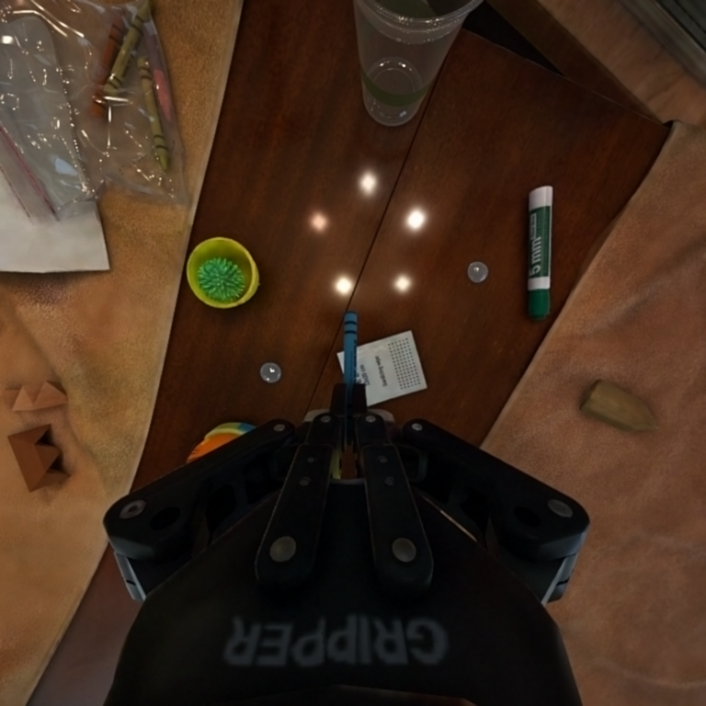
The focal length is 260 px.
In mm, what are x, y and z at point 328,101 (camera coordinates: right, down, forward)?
(-23, -233, 245)

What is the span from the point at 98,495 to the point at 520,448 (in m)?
0.458

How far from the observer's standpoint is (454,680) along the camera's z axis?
4.2 centimetres

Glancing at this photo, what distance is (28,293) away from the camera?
251mm

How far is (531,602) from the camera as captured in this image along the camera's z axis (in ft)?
0.171

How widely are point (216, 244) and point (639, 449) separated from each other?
18.72 inches

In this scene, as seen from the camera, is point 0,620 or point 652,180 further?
point 0,620

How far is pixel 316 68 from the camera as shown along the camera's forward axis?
241mm

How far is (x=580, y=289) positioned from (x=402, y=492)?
30.9 cm

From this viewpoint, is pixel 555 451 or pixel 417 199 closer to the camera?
pixel 417 199

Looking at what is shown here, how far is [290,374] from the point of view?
27.8 centimetres

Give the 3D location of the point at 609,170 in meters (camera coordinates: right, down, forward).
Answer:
(0.248, -0.176, 0.255)

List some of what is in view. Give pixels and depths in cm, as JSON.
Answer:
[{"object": "light wooden block", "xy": [16, 397], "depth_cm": 26.0}, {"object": "olive-green block", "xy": [626, 416], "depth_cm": 26.5}, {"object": "green spiky ball", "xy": [222, 273], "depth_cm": 23.1}, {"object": "dark wooden block", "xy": [40, 455], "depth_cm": 26.1}]

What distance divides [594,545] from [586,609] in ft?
0.274

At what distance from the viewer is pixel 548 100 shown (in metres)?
0.246

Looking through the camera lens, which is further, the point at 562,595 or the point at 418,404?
the point at 418,404

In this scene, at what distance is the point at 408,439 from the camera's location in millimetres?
102

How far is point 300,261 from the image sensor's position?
0.263m
